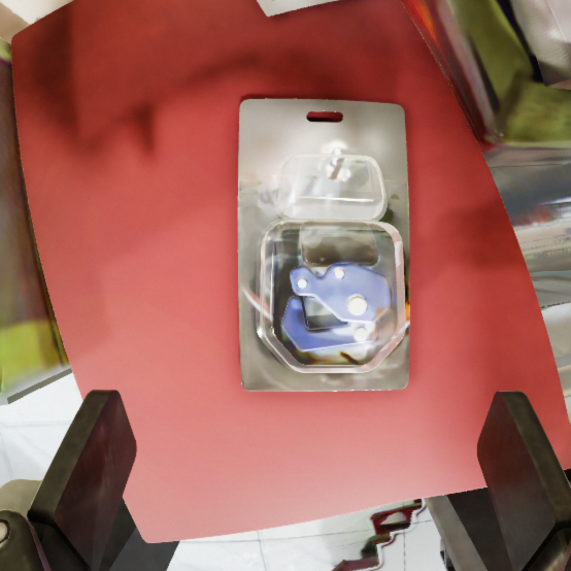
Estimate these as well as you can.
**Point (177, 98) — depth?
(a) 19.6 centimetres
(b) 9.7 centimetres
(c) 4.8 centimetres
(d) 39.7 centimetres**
(a) 19.6 centimetres

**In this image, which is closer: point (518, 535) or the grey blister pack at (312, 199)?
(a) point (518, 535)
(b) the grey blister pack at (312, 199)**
(a) point (518, 535)

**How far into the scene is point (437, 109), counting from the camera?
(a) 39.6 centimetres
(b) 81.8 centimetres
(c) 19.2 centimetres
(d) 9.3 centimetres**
(c) 19.2 centimetres

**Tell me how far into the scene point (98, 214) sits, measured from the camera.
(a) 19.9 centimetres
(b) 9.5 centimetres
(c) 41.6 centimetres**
(a) 19.9 centimetres

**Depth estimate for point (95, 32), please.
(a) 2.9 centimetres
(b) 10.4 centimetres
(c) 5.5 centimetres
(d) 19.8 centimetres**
(d) 19.8 centimetres

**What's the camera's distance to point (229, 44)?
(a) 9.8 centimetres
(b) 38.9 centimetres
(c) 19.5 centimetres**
(c) 19.5 centimetres

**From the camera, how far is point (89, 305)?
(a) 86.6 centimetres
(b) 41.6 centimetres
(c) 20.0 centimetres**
(c) 20.0 centimetres

